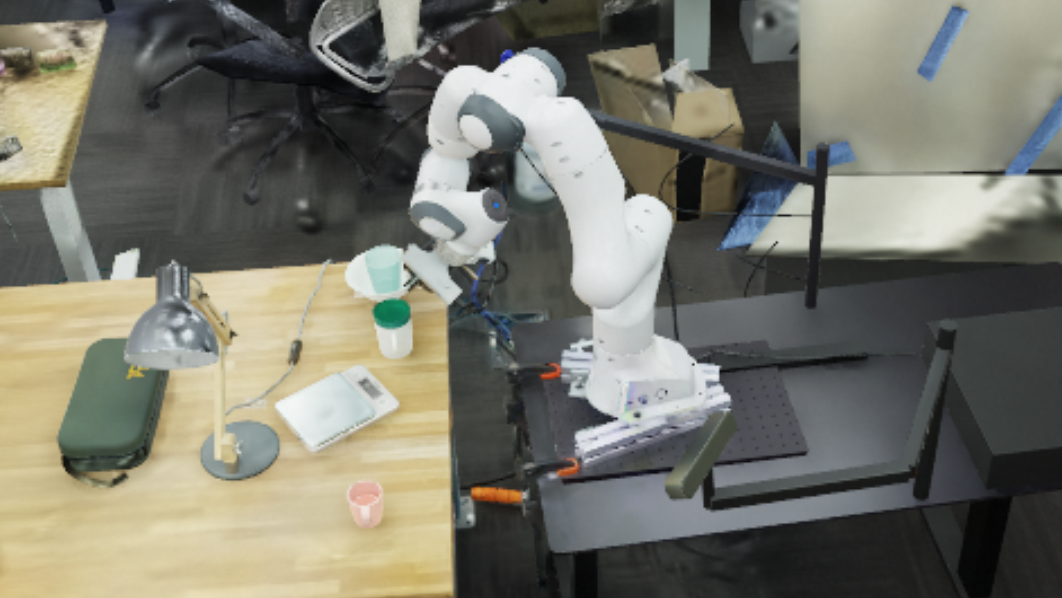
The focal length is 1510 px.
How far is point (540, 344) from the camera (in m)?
3.016
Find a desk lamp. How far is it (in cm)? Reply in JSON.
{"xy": [183, 314], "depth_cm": 240.9}
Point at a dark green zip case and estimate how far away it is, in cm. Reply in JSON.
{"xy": [91, 443], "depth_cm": 276.8}
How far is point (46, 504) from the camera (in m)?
2.754
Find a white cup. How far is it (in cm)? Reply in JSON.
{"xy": [391, 326], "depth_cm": 294.9}
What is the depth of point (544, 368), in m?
2.913
